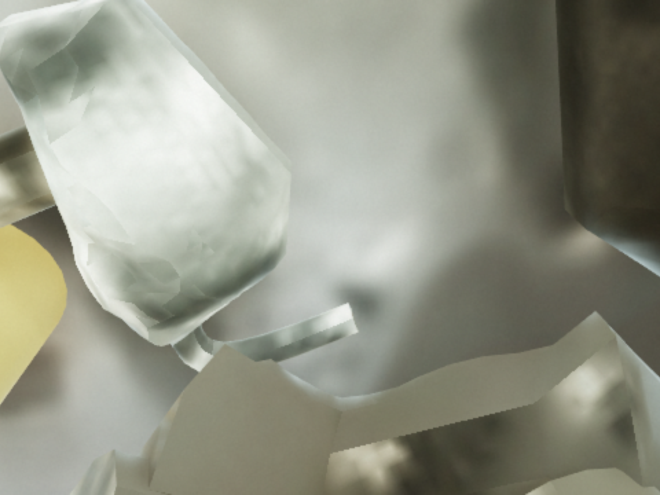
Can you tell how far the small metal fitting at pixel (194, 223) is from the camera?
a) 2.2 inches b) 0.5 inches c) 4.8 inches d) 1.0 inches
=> a
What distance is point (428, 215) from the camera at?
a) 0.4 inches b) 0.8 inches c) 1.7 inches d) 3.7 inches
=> d
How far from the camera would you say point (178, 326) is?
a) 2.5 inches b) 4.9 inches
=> a
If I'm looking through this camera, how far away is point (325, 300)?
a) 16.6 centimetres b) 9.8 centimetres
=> b
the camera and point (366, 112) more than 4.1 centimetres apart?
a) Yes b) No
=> a
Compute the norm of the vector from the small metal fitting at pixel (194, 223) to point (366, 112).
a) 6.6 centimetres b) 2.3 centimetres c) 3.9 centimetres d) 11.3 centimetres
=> c
